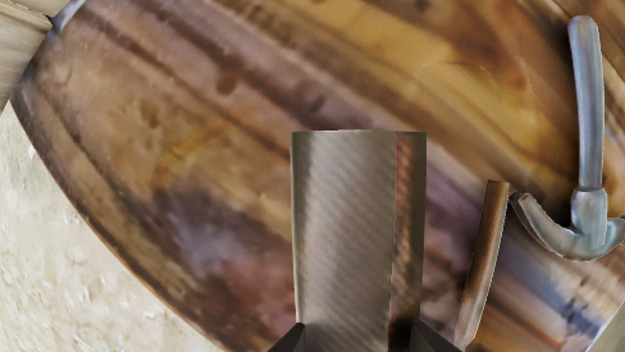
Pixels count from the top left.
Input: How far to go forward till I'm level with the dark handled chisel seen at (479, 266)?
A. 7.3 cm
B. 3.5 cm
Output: A
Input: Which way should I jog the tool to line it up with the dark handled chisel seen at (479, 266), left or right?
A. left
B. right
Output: B
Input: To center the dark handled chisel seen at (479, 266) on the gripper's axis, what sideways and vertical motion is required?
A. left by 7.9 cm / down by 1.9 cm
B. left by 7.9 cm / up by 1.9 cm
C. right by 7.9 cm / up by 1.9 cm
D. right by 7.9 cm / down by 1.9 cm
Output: D
